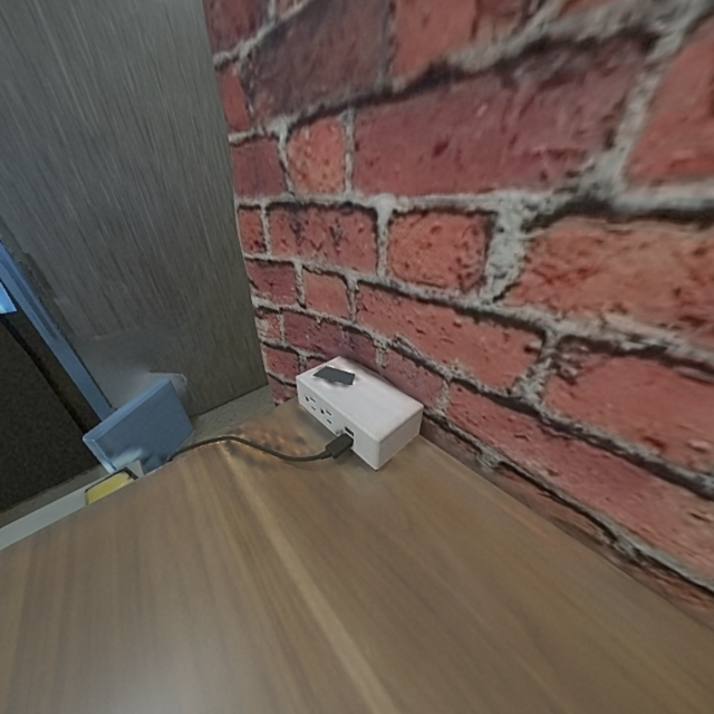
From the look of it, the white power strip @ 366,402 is 28.5cm from the camera.
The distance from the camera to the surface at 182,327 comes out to 133.3cm.
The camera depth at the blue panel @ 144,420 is 114.9cm.
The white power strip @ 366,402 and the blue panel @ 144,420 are 128.1cm apart.
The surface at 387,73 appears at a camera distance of 19.1cm.
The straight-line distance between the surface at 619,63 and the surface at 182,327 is 156.2cm.
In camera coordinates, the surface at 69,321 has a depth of 104.9cm.
